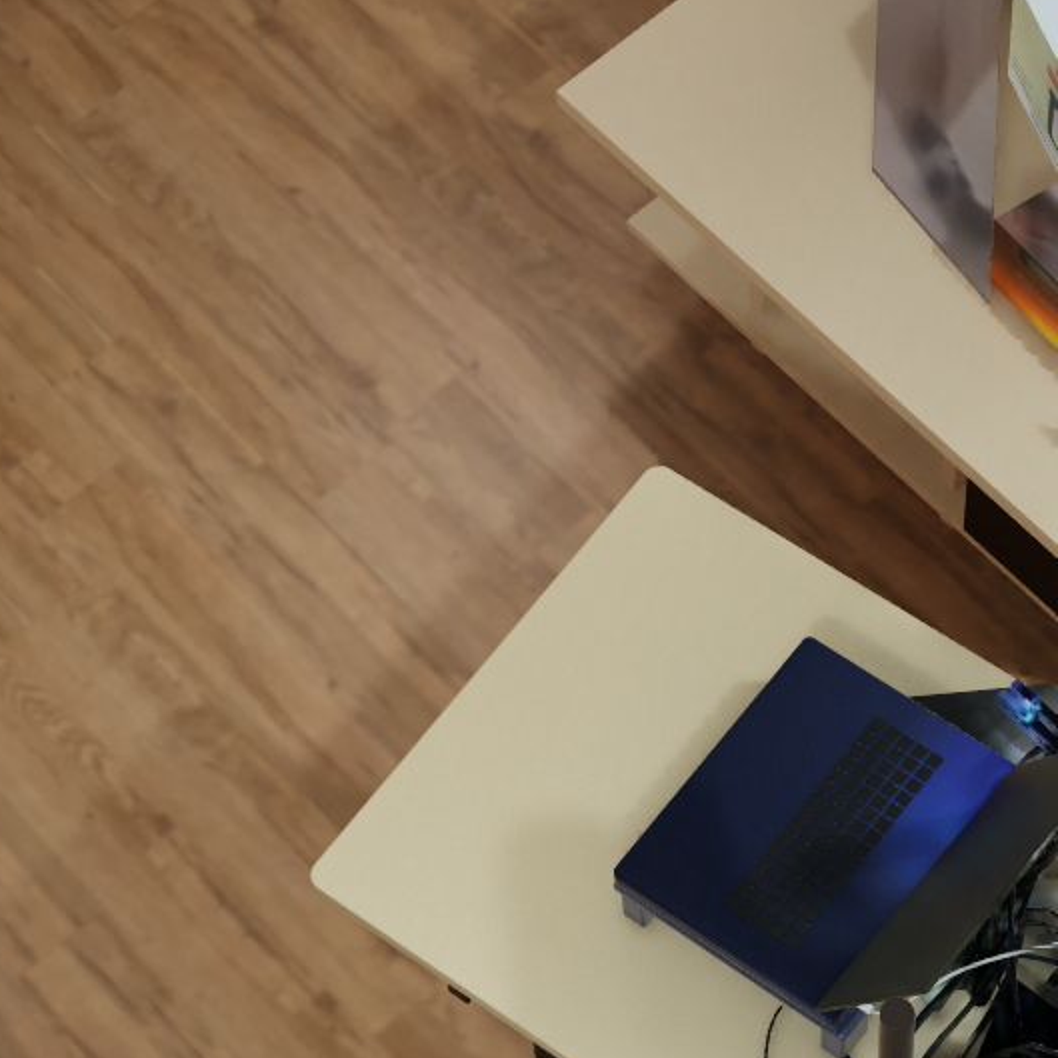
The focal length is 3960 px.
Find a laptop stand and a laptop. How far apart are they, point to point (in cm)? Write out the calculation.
Laptop stand: at (833, 1043), depth ≈ 429.9 cm
Laptop: at (857, 905), depth ≈ 429.8 cm
Offset across the image ≈ 15.2 cm
Depth offset = 429.9 - 429.8 = 0.1 cm
Distance = √(offset across the image² + depth offset²) = √(15.2² + 0.1²) = 15.2 cm
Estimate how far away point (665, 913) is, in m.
4.339
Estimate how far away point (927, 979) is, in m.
4.009
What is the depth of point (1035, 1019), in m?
4.277
